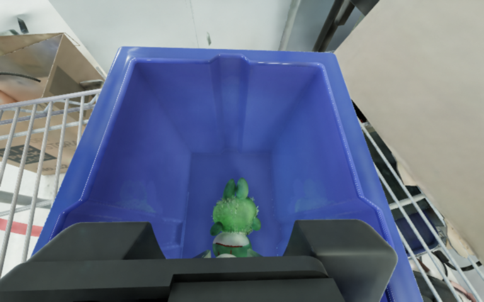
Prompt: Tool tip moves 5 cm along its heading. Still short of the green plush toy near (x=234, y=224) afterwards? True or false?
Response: False

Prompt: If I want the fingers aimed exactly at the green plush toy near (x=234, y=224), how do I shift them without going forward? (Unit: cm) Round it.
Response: 0 cm right, then 1 cm up

